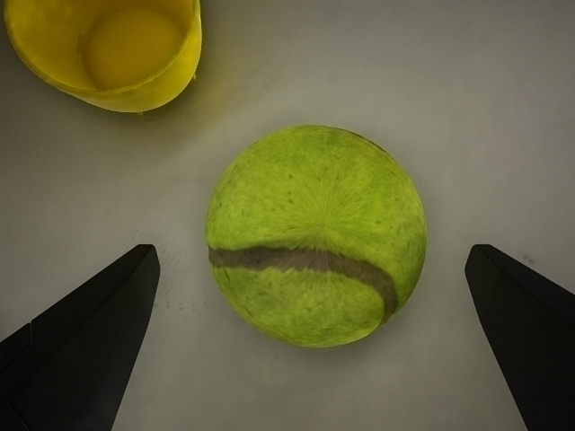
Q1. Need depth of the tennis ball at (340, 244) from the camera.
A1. Around 3.2 inches

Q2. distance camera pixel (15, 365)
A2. Around 2.4 inches

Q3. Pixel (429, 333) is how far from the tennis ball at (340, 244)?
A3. Around 3.2 inches

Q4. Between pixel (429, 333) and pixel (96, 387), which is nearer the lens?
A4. Pixel (96, 387)

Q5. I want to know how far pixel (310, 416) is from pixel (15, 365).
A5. Around 4.1 inches

